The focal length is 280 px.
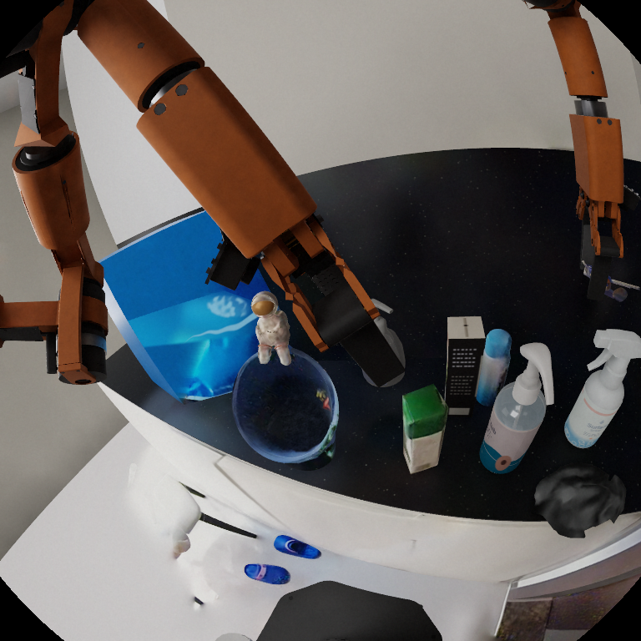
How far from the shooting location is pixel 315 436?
384mm

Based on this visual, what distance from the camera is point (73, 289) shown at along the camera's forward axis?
0.21 metres

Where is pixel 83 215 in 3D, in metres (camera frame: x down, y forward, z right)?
(-0.094, 0.178, -0.211)

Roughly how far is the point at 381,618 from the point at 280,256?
0.87 metres

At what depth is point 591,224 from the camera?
0.590ft

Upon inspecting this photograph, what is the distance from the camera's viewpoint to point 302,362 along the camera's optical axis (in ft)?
1.34

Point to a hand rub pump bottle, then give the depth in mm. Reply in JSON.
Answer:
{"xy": [507, 421], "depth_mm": 241}

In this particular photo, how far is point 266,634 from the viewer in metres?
0.42

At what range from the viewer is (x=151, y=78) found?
80 mm

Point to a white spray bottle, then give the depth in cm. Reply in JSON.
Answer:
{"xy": [587, 431], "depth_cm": 24.0}

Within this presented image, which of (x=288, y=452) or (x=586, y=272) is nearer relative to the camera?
(x=586, y=272)

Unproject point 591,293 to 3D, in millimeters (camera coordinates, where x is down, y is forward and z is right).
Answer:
(-30, 212, 303)

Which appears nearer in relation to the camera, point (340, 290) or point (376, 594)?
point (340, 290)

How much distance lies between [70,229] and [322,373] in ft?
1.10

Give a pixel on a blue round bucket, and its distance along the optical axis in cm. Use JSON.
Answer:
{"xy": [275, 405], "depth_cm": 45.8}

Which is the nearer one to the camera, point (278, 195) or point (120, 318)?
point (278, 195)

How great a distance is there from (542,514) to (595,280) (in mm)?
285

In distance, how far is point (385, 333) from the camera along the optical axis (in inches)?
17.87

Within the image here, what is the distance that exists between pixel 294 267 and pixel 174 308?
1.399ft

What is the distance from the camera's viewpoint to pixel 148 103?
101 millimetres

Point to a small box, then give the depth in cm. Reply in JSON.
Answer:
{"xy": [470, 335], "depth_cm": 31.2}
